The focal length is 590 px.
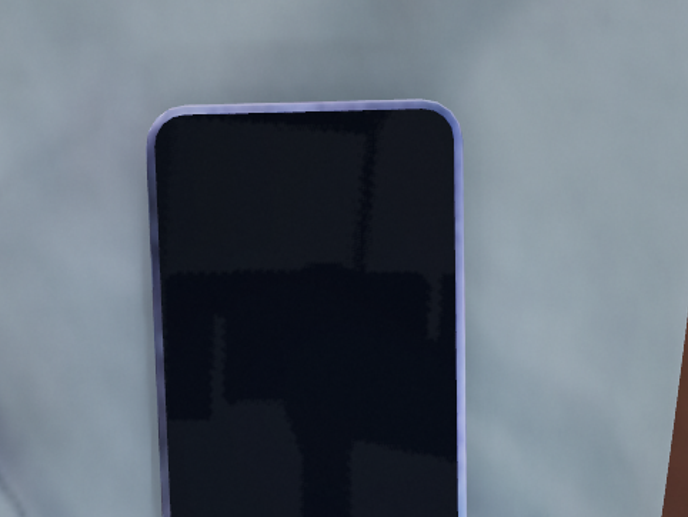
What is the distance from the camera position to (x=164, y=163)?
0.141 meters

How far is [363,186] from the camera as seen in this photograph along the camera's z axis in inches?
5.63

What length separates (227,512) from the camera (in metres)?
0.145

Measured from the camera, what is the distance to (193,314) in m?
0.143

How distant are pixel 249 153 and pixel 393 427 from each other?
7.6 cm

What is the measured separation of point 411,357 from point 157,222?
2.76 inches

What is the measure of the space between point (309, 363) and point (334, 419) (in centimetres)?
1.5

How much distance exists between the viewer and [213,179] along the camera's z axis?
0.465 feet

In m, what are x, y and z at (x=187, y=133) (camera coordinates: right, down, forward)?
(-0.038, -0.030, 0.141)

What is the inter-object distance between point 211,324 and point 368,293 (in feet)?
0.128

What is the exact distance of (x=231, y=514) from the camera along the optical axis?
14.6 cm

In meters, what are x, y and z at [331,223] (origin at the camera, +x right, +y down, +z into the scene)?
(-0.003, -0.008, 0.143)

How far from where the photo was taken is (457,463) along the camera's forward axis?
147 millimetres

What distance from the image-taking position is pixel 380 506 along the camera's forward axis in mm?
147
